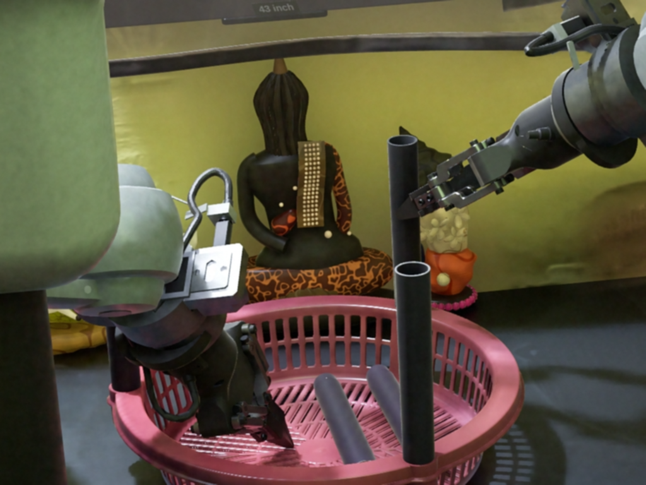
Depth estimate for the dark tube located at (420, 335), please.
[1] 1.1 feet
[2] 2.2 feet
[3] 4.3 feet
[3]
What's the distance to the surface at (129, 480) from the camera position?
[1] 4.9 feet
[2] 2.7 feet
[1]
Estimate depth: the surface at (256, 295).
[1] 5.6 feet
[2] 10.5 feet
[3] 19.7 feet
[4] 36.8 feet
[1]
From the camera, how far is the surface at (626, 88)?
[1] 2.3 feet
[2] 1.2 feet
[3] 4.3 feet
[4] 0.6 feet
[3]
